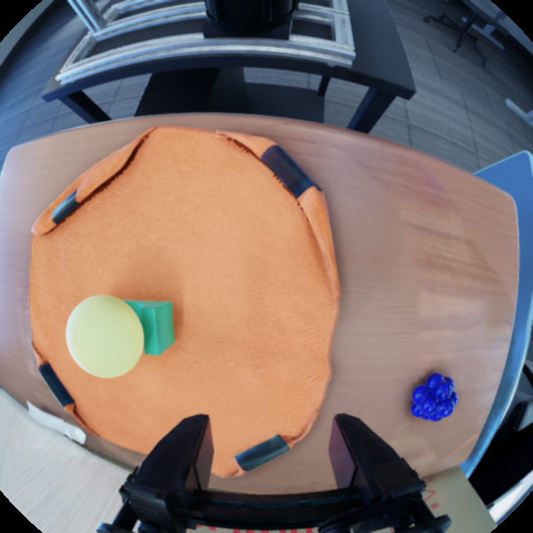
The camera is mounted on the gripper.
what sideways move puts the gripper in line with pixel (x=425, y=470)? For the fingers to line up with pixel (x=425, y=470), the hand should shift 18.3 cm right.
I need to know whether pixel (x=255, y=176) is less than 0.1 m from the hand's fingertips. No
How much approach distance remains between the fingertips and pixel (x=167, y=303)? Ignoring sideways offset, pixel (x=167, y=303) is ahead of the fingertips along the gripper's axis by 6.2 cm.
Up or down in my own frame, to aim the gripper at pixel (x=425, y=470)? In the end effector's frame, pointing straight at pixel (x=425, y=470) requires the gripper to move down.
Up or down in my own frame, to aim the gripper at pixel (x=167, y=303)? In the gripper's own frame, the vertical direction toward pixel (x=167, y=303) is up.
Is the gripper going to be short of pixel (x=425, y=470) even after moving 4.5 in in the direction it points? No
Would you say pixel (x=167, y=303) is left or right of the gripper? Pixel (x=167, y=303) lies to the gripper's left.
